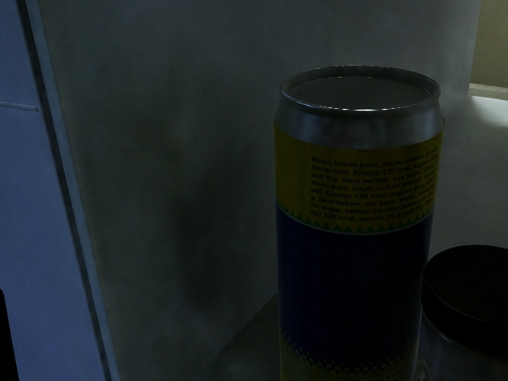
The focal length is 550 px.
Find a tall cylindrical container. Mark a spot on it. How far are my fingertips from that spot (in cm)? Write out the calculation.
Where the fingertips would meet: pixel (299, 313), depth ≈ 8.5 cm
Tall cylindrical container: pixel (385, 152), depth ≈ 16.0 cm
Forward = object depth - fingertip depth = 16.0 - 8.5 = 7.5 cm
Right of the fingertips ≈ 2.7 cm
Down from the fingertips ≈ -3.1 cm
Total distance = sqrt(forward^2 + right^2 + down^2) = sqrt(7.5^2 + 2.7^2 + (-3.1)^2) = 8.6 cm
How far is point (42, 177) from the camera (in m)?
0.184
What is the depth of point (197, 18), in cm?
20.7
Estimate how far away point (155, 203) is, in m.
0.209
